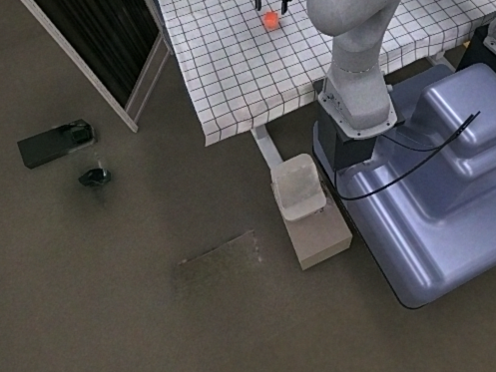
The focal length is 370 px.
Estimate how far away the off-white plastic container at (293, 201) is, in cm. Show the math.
True size ≈ 21.5 cm
Edge pixels: (288, 159), (306, 214)
Apparent size = √((306 - 288)² + (214 - 159)²) = 58 px
Depth = focal length × true size / apparent size = 370 × 21.5 / 58 = 137.2 cm
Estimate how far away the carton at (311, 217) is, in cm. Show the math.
True size ≈ 21.0 cm
Edge pixels: (287, 230), (337, 205)
Apparent size = √((337 - 287)² + (230 - 205)²) = 56 px
Depth = focal length × true size / apparent size = 370 × 21.0 / 56 = 138.8 cm
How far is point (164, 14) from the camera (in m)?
1.22
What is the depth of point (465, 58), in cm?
118.6
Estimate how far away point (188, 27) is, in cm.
117.9
